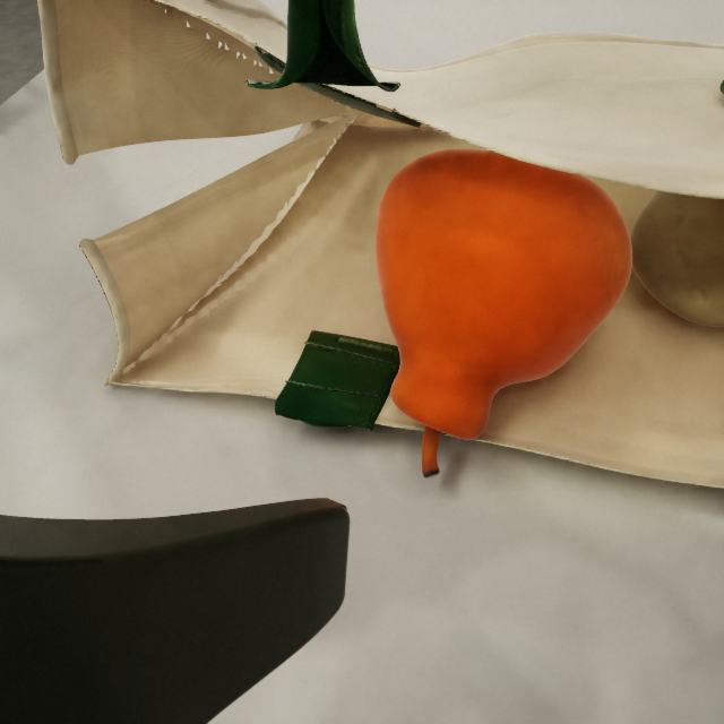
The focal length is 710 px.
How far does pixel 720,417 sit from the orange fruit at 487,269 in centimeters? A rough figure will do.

About 10 centimeters apart.

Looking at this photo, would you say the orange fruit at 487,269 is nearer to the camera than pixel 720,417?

yes

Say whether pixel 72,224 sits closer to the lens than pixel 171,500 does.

no

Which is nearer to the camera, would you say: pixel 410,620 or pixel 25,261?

Closer: pixel 410,620

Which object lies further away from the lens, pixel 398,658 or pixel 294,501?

I'd go with pixel 398,658.

